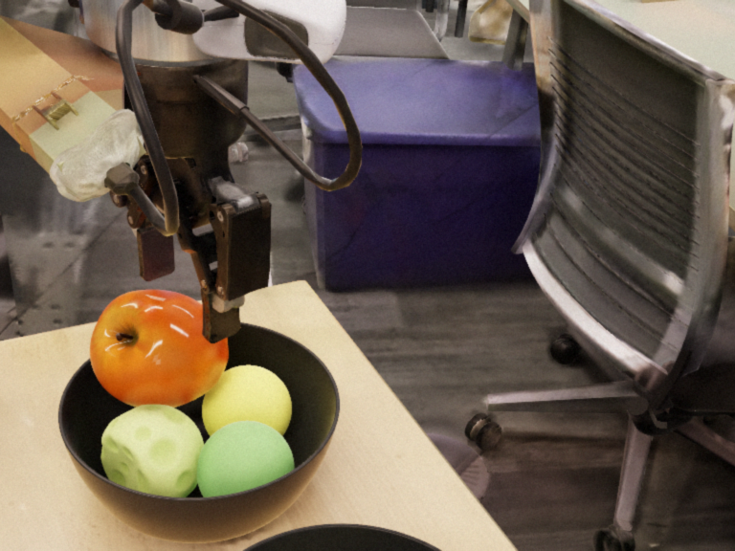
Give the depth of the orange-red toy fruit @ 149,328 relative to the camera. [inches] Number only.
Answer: 22.2
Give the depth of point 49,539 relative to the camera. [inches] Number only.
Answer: 22.2
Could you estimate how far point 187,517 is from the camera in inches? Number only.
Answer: 20.6
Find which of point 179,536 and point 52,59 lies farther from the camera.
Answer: point 179,536
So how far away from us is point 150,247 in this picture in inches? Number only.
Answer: 23.0
